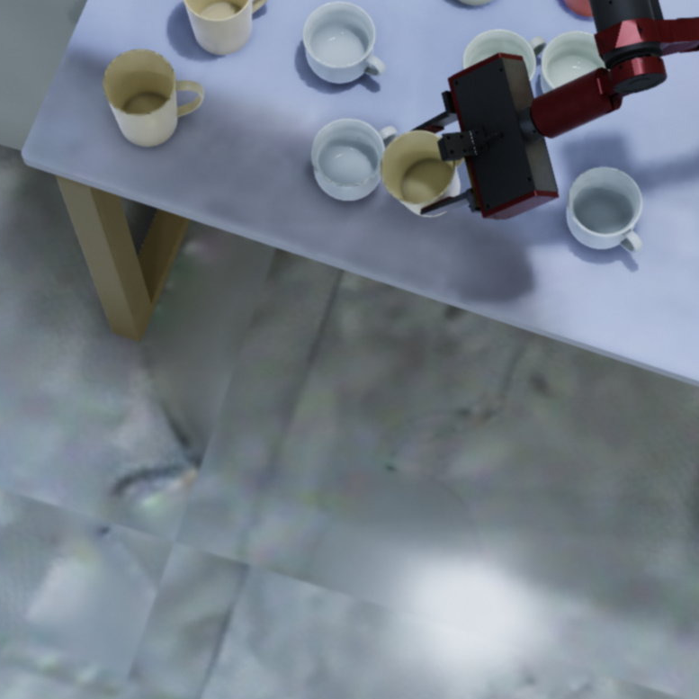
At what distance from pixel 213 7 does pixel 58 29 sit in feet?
1.111

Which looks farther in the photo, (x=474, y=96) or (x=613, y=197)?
(x=613, y=197)

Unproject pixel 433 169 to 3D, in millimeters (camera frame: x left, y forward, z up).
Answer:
(-94, 2475, 203)

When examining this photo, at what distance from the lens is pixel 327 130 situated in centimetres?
249.7

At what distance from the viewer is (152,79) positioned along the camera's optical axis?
2543 millimetres

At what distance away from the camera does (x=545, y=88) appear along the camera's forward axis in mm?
2537

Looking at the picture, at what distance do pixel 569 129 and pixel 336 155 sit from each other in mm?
365

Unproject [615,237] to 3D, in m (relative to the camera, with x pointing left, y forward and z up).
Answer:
(-0.299, 2.469, 0.126)

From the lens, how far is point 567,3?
102.47 inches

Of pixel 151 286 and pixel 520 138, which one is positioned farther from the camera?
pixel 151 286

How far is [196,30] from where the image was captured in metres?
2.549

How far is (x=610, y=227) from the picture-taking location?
99.15 inches

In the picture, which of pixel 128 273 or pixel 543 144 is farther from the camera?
pixel 128 273

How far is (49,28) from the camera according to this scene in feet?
9.428

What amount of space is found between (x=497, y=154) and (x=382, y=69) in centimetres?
27.0

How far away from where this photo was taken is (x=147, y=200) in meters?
2.543

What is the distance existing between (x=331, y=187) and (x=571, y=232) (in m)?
0.278

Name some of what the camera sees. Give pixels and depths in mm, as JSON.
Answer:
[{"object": "white cup", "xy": [615, 198], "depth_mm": 2523}]
